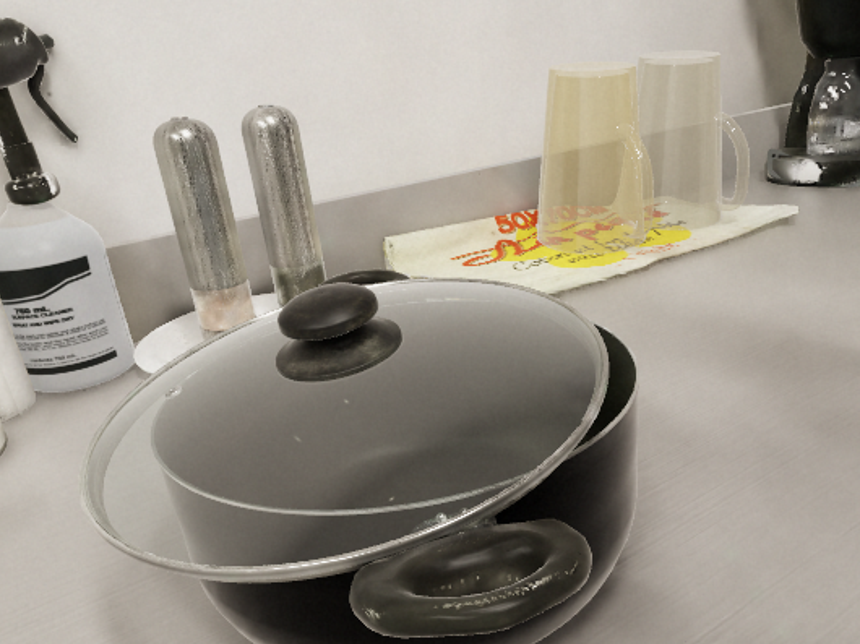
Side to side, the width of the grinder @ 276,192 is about 5 centimeters.
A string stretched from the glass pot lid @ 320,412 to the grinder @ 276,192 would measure 44 centimeters.
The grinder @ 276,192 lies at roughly 69 centimeters from the camera.
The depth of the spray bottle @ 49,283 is 65 centimeters.
